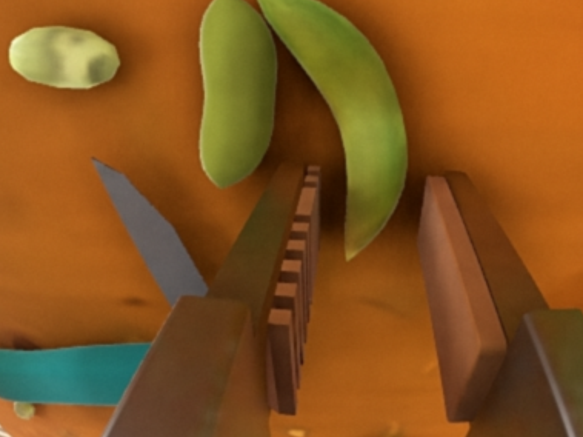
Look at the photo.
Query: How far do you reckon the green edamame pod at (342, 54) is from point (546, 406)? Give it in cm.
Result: Approximately 4.8 centimetres.
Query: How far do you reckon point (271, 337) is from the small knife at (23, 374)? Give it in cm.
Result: Approximately 11.3 centimetres.
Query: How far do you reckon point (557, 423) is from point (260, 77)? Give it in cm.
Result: Approximately 5.4 centimetres.
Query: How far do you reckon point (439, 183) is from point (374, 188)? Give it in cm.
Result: Approximately 1.1 centimetres.
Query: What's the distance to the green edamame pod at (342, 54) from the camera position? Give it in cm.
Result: Approximately 5.3 centimetres.
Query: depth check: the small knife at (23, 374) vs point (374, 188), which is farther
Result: The small knife at (23, 374).
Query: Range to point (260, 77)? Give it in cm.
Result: Approximately 5.7 centimetres.
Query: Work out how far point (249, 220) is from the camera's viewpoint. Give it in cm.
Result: Approximately 5.4 centimetres.
